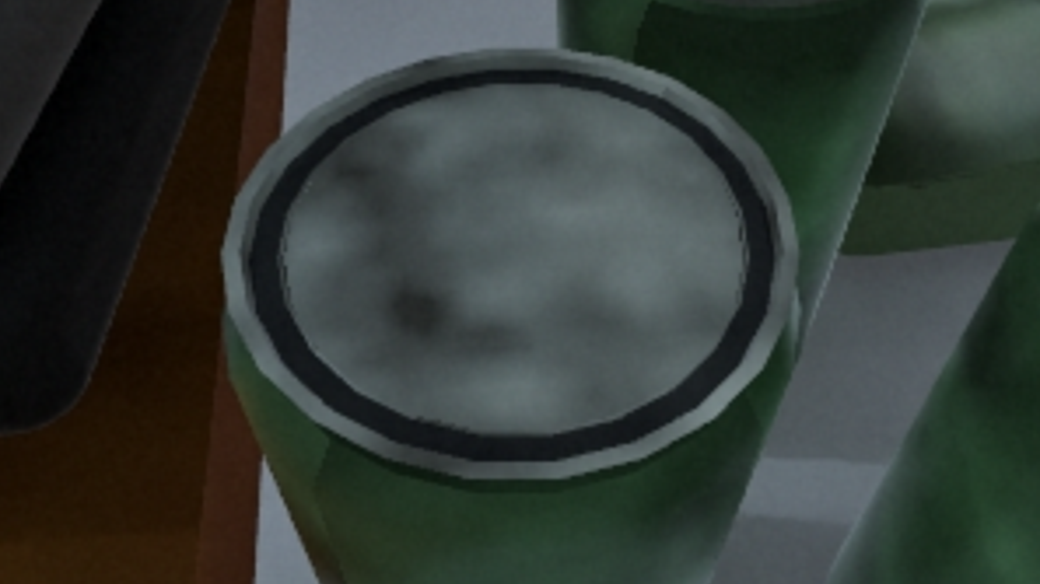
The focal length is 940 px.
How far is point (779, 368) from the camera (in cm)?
9.6
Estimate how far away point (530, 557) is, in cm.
8.5
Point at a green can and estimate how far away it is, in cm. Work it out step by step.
Location: (446, 271)
Endpoints: (287, 513), (797, 292)
Size in the image = sqrt((797 - 287)^2 + (513 - 292)^2) = 556 px
Actual size: about 5.5 cm
Depth = focal length * actual size / size in the image = 940 * 5.5 / 556 = 9.3 cm
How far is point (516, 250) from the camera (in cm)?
9.6
